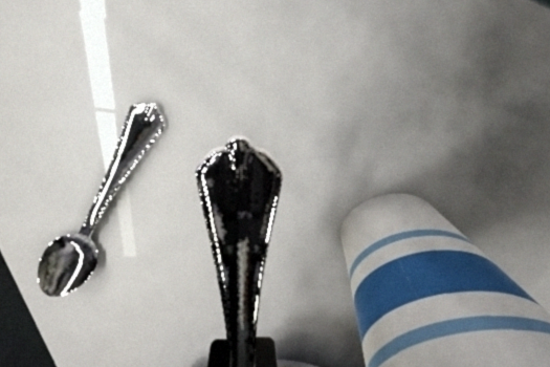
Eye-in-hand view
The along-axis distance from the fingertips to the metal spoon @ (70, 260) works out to 91 mm.
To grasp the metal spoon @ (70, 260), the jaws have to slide left.
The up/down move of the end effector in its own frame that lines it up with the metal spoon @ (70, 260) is 42 mm down.
